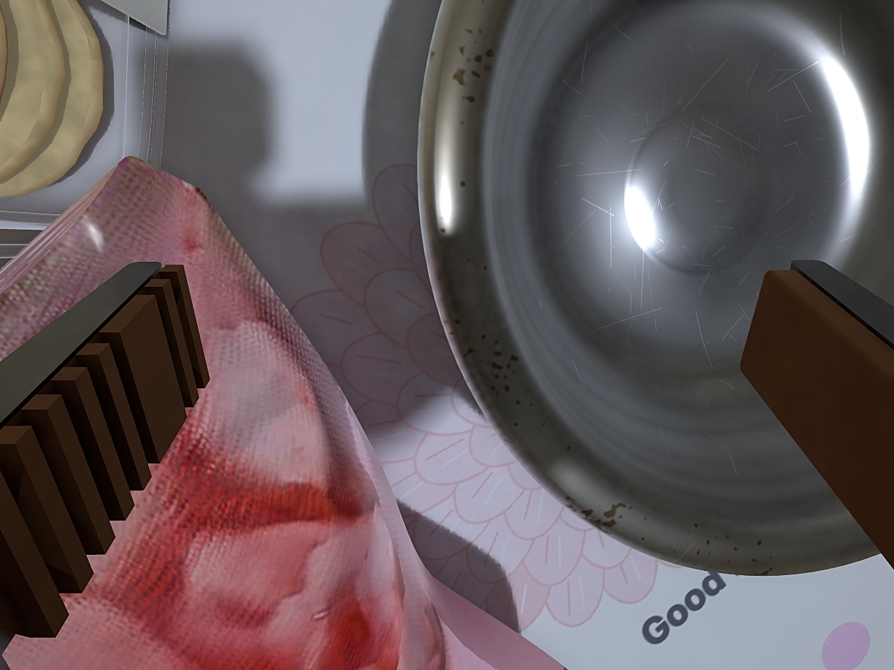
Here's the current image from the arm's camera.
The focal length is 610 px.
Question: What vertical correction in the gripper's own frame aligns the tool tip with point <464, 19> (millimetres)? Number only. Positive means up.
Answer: 31

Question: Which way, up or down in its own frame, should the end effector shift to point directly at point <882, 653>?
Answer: down

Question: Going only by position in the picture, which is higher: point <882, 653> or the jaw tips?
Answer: the jaw tips

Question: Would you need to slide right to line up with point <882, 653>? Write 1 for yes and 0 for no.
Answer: 1

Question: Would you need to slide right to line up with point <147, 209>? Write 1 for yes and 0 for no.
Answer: 0

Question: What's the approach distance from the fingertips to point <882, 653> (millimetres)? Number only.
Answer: 74

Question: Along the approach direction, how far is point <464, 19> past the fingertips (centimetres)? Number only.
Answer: 5.5

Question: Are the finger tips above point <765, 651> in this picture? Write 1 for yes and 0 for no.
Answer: 1

